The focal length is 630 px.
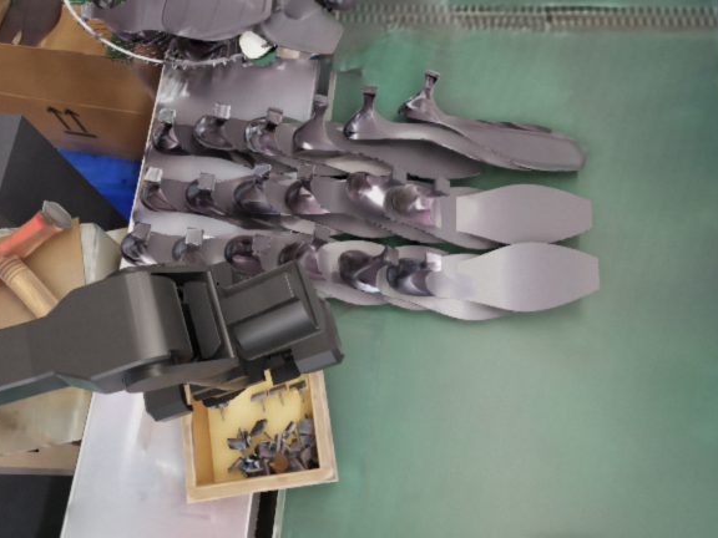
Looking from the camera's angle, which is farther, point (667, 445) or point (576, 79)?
point (576, 79)

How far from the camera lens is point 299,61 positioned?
2.712ft

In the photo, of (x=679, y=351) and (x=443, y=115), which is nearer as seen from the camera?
(x=679, y=351)

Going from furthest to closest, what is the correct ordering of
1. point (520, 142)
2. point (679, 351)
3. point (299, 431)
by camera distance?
1. point (520, 142)
2. point (679, 351)
3. point (299, 431)

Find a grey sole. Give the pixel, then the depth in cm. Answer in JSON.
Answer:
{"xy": [217, 136], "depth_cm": 74.9}

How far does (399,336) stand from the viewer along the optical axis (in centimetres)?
72.3

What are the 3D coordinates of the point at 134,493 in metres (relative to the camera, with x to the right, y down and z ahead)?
(-0.240, 0.240, 0.660)

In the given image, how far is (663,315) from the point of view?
71.8cm

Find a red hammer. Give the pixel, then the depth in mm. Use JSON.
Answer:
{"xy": [10, 267], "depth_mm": 691}

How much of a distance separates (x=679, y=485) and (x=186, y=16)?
72.4 cm

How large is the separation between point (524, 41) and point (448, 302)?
387 mm

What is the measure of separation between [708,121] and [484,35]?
0.30 meters

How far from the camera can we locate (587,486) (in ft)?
2.17

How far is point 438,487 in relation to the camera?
2.193 feet

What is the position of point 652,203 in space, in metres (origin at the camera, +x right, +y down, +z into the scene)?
(0.349, -0.078, 0.765)

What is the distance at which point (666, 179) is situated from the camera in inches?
30.49

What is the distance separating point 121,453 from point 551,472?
0.46m

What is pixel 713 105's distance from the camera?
0.81m

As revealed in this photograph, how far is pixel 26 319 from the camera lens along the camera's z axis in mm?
696
